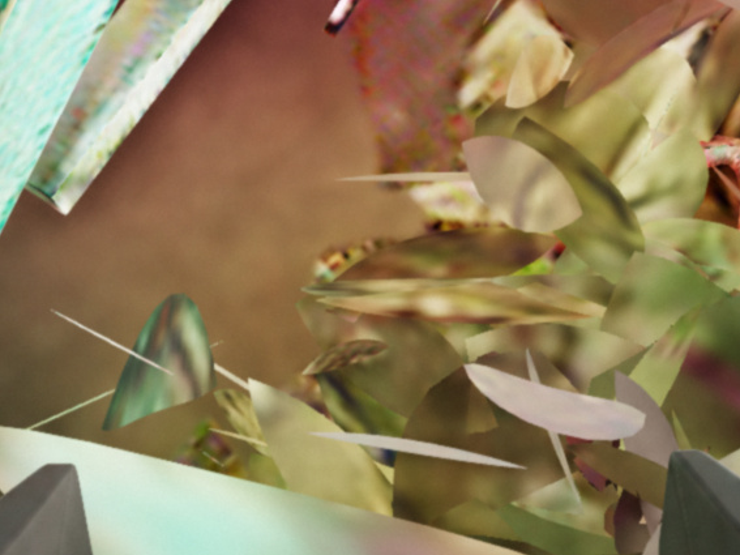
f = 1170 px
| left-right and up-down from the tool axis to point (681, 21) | 88 mm to the right; 27 mm down |
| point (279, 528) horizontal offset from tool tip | 10 mm to the left |
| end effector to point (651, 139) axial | 211 mm |
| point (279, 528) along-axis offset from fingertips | 14 mm |
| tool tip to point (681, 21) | 244 mm |
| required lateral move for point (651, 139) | right |
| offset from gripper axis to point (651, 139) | 81 mm to the right; 56 mm down |
